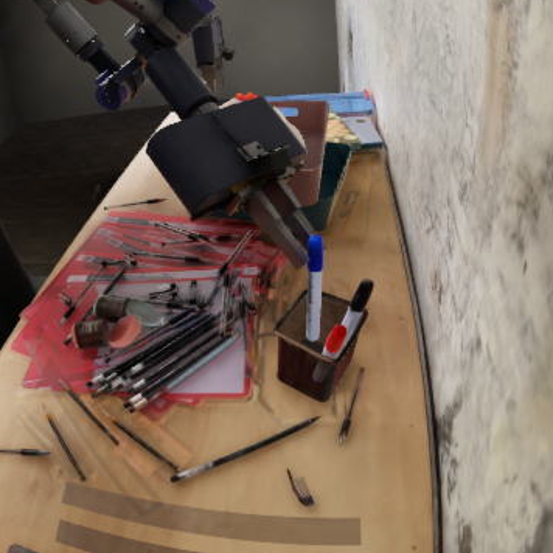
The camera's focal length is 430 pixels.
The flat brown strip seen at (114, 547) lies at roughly 0.342 m from the camera.
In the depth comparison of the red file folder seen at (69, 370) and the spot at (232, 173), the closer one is the spot at (232, 173).
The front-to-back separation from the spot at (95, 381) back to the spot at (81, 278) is 0.148 m.
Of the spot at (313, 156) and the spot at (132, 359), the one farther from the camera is the spot at (313, 156).
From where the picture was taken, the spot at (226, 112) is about 0.413 m away.
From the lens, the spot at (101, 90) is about 0.862 m away.
